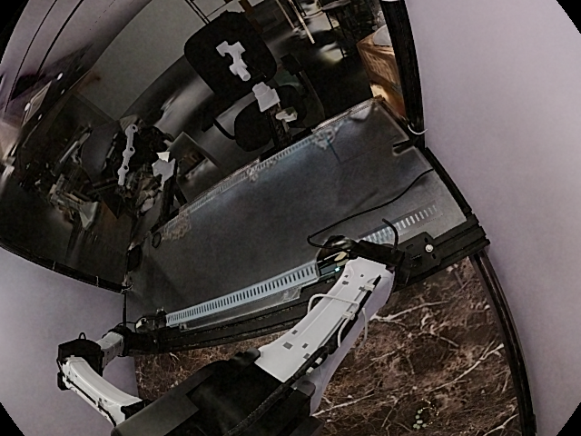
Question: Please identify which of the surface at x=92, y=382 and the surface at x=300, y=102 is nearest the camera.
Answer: The surface at x=92, y=382

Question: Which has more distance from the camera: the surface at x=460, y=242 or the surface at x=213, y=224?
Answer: The surface at x=213, y=224

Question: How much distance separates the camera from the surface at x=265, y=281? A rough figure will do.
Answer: ~55 cm

